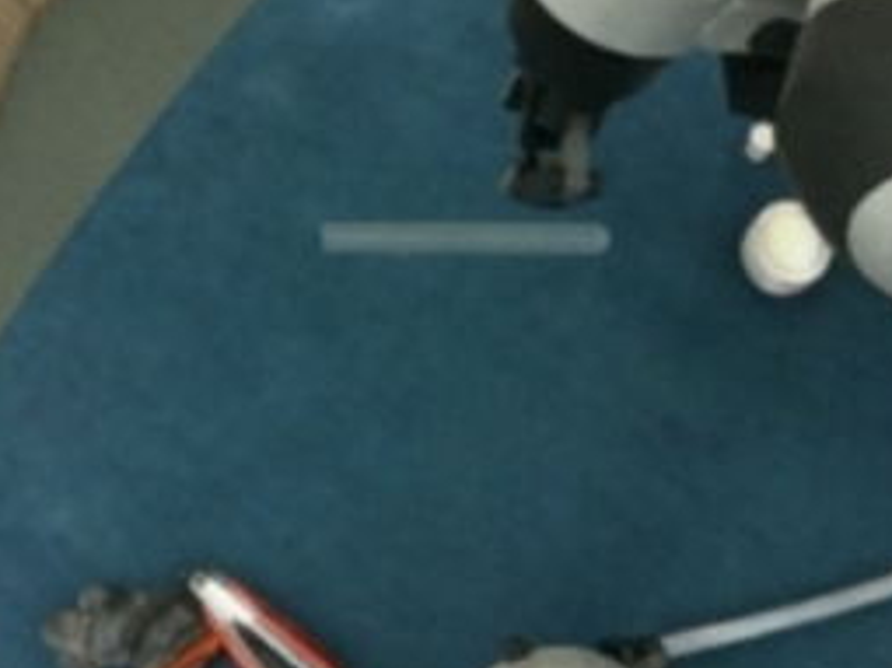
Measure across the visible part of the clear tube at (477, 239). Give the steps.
True span ≈ 19.7 cm
Edge pixels: (322, 239), (608, 239)
Apparent span = 608 − 322 = 286 px
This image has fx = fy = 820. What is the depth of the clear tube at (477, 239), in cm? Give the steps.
Depth = focal length × true span / apparent span = 820 × 19.7 / 286 = 56.5 cm
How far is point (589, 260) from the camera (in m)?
0.556
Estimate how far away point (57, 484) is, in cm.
57.1
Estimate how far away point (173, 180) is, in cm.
62.4
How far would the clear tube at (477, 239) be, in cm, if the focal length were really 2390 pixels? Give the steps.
Depth = focal length × true span / apparent span = 2390 × 19.7 / 286 = 164.6 cm
